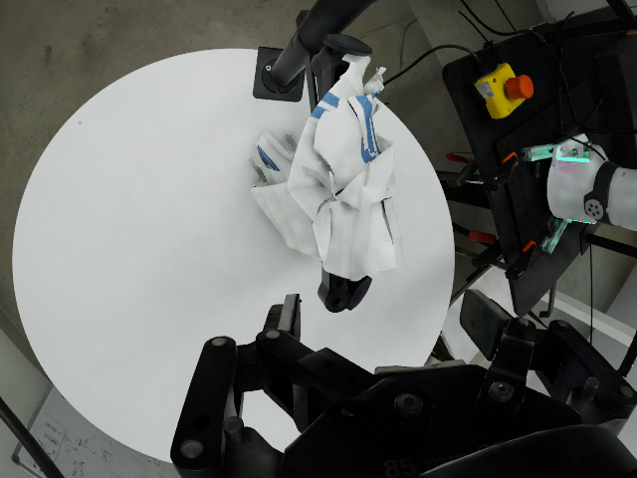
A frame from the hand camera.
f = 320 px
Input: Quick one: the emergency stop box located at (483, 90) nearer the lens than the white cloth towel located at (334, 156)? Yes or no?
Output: no
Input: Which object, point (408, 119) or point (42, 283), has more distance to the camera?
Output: point (408, 119)
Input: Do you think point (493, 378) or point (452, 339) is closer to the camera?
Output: point (493, 378)
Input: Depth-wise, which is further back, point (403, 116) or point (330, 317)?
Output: point (403, 116)
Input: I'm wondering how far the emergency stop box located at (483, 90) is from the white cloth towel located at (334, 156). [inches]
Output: 14.6 in
